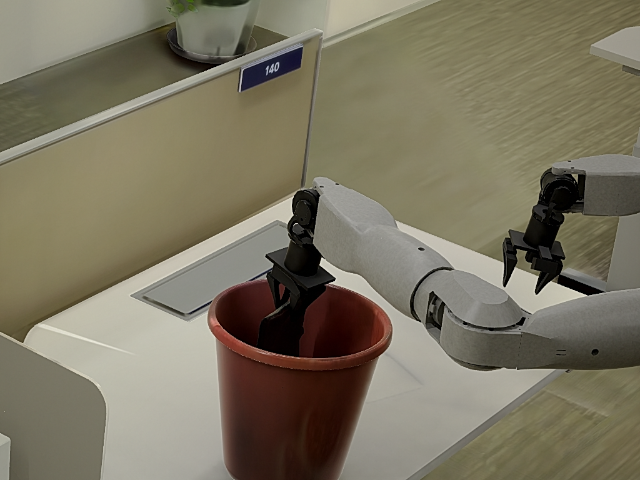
Estimate the camera's range to pixel [624, 299]. Answer in centimetres. Format: JSON

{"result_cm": 305}

Based on this photo, what's the distance between pixel [275, 387] and pixel [322, 185] (centimetres)? Format: JSON

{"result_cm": 33}

I'd like the distance from the camera to pixel [262, 359]. Answer in centimetres. Format: JSON

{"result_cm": 332}

camera to pixel [322, 185] distance pls
Answer in centimetres. Format: JSON

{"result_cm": 331}

What's the depth to pixel [309, 465] (centimetres)? Format: JSON

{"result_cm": 345}

Please tell me the depth of pixel [430, 252] as seen from the camera. Answer in centimetres. Format: JSON

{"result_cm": 313}

